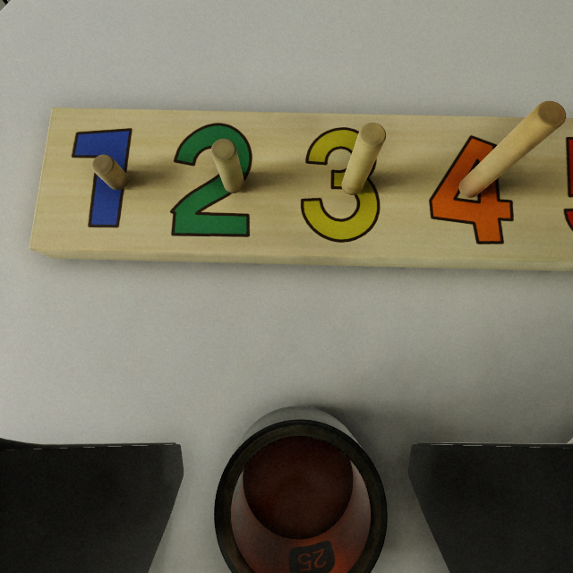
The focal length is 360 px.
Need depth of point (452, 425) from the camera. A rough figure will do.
5 in.
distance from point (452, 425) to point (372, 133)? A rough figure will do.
4 in.
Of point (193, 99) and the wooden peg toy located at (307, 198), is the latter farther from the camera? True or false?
False.
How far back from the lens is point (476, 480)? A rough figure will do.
3 in.
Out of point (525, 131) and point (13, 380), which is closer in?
Point (525, 131).
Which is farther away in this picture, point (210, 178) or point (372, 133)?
Point (210, 178).
